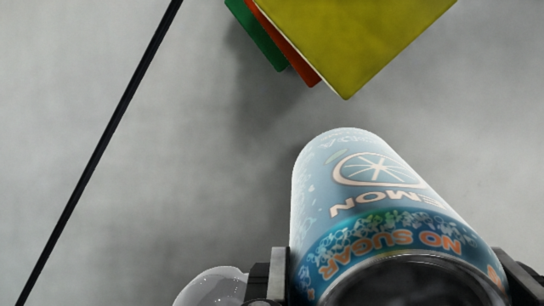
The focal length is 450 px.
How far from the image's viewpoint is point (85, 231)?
1.088 ft

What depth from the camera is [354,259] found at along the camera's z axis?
4.61 inches

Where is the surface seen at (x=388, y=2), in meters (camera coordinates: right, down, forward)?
(0.038, -0.049, 0.147)

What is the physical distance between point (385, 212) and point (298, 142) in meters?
0.19

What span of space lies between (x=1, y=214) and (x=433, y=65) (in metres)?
0.33

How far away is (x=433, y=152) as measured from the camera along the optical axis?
0.31 meters

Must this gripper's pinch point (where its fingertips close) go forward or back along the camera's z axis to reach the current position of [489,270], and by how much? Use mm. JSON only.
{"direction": "back", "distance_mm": 44}

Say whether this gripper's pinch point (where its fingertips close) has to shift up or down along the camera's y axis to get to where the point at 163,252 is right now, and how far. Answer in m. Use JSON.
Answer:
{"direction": "down", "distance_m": 0.033}

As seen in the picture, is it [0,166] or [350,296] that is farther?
[0,166]

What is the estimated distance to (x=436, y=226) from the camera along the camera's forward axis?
0.396 feet

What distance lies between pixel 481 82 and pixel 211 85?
0.18 m

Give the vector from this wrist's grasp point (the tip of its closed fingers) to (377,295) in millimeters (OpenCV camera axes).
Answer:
(-11, -3, -45)

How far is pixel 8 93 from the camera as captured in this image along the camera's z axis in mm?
312

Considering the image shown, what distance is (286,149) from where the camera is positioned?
311mm

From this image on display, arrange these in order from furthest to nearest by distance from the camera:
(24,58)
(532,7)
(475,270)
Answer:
(24,58)
(532,7)
(475,270)

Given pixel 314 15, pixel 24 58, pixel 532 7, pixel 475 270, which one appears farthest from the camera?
pixel 24 58

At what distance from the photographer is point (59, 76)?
30.8 centimetres

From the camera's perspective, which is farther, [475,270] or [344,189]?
[344,189]

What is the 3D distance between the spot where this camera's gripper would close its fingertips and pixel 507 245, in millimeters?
204

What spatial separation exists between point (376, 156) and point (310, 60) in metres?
0.06

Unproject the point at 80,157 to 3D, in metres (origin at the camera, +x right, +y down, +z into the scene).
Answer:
(-0.137, 0.003, 0.320)

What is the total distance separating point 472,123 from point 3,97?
0.32 meters

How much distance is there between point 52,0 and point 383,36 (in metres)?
0.24

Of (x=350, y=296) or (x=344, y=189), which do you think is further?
(x=344, y=189)

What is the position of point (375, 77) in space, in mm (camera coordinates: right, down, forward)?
(69, -50, 298)

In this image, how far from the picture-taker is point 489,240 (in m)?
0.32

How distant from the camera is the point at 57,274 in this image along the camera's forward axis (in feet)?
1.11
